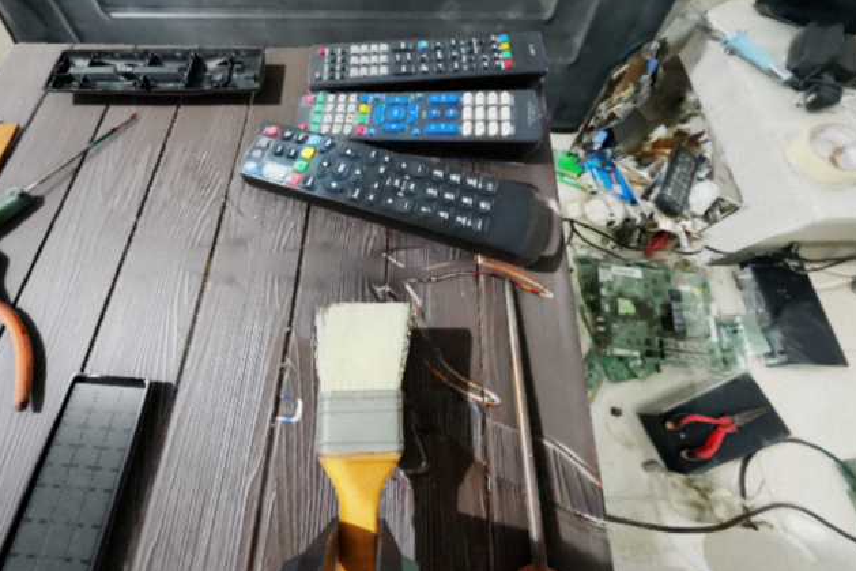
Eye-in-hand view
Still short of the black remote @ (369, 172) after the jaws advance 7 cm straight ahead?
nope

